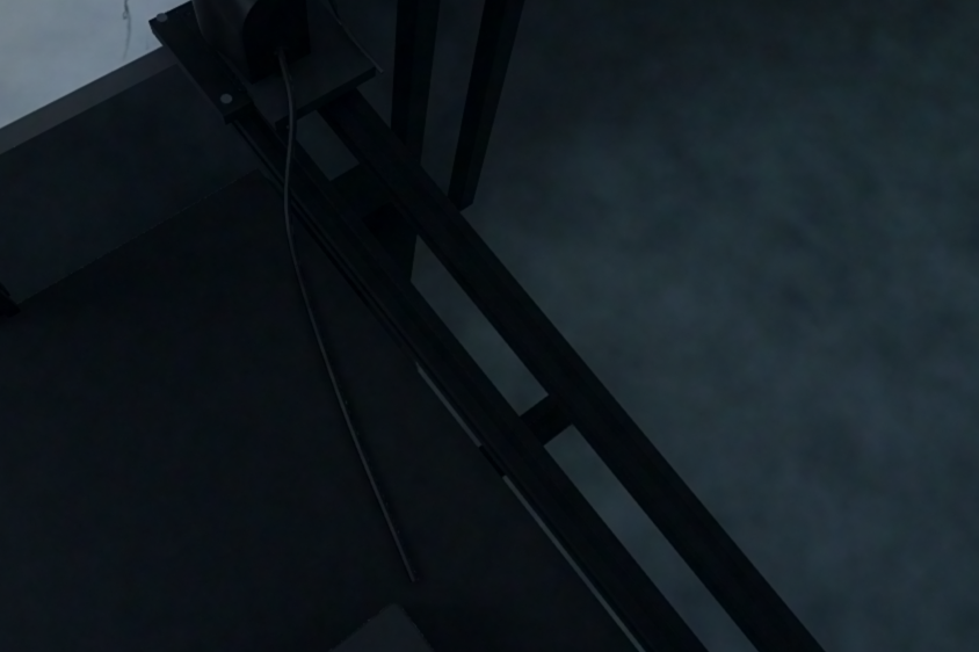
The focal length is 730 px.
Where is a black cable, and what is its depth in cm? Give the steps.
Location: (379, 498)
Edge pixels: (294, 268), (412, 582)
Size in pixels = sqrt((412 - 294)^2 + (582 - 268)^2) = 335 px
Actual size: about 27.0 cm
Depth = focal length * actual size / size in pixels = 730 * 27.0 / 335 = 58.8 cm
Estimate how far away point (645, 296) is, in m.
1.472
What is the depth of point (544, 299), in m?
1.444
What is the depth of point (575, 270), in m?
1.469
